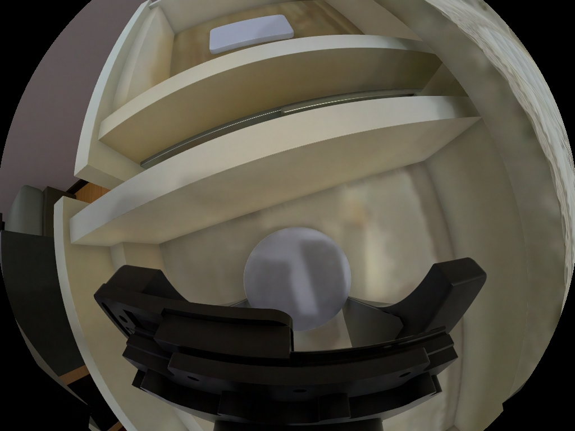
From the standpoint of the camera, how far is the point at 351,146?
95 millimetres

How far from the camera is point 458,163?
128mm

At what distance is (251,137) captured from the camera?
82 mm

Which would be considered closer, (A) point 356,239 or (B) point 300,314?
(B) point 300,314

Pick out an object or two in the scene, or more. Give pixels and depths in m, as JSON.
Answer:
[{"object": "small white box", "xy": [279, 31], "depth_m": 0.185}, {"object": "round white compact", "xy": [288, 284], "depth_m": 0.132}]

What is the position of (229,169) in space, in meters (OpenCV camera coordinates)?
(-0.024, -0.019, 0.081)

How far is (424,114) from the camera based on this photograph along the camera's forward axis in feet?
0.272

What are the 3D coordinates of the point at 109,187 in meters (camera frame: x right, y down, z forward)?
(-0.139, -0.022, 0.112)

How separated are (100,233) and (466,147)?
27.6 centimetres

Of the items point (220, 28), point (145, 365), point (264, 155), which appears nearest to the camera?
point (145, 365)

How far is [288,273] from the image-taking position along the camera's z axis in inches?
5.25

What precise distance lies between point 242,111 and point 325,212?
0.106 m

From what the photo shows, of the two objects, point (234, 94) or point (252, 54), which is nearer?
point (252, 54)

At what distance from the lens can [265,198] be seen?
144 mm

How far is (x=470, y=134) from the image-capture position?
0.103 metres

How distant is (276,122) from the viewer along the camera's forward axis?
0.272ft

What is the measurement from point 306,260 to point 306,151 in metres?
0.076

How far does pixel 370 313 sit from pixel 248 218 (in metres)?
0.121
